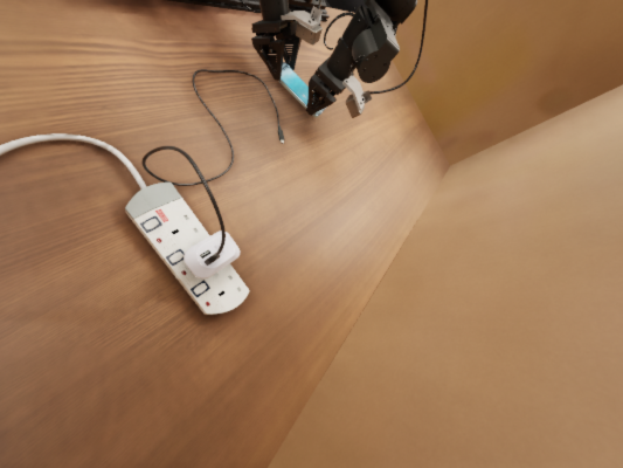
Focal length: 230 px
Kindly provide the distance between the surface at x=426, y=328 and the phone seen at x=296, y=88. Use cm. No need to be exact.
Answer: 58 centimetres.
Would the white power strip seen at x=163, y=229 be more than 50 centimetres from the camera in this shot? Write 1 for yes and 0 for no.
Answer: 0
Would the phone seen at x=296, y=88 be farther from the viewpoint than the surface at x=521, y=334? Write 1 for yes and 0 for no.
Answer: 1
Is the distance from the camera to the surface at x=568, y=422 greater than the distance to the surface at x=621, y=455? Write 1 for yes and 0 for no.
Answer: 1
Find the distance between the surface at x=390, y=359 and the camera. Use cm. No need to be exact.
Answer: 36 centimetres.
